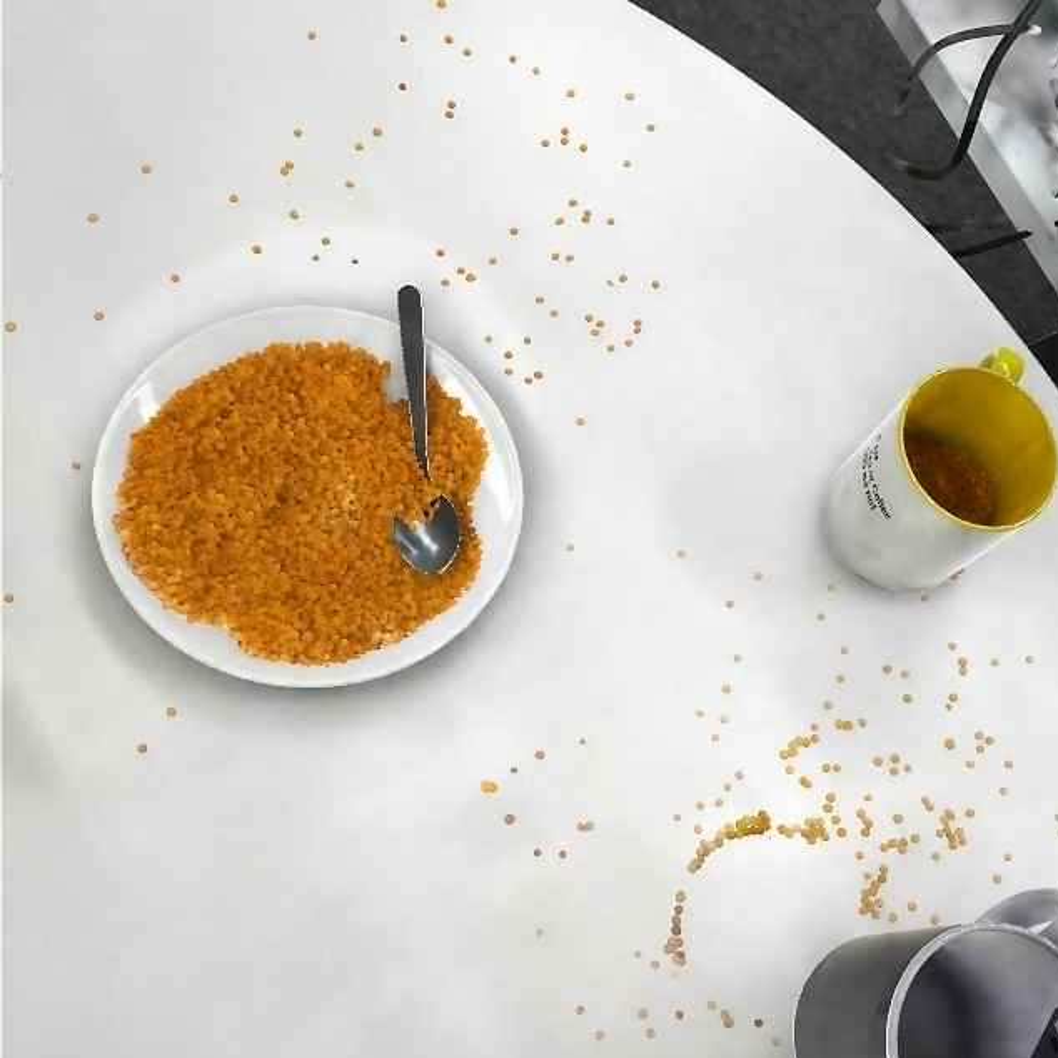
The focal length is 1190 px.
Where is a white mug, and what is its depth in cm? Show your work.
Pixel: (901, 496)
Edge pixels: (832, 548), (1039, 407)
Size in pixels = √((1039 − 832)² + (548 − 407)²) = 250 px
Real size ≈ 12.1 cm
Depth = focal length × real size / size in pixels = 1190 × 12.1 / 250 = 57.6 cm
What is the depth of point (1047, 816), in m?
0.612
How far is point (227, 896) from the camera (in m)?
0.511
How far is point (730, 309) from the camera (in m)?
0.647
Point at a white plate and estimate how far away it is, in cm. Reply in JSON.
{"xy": [493, 504], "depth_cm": 57.1}
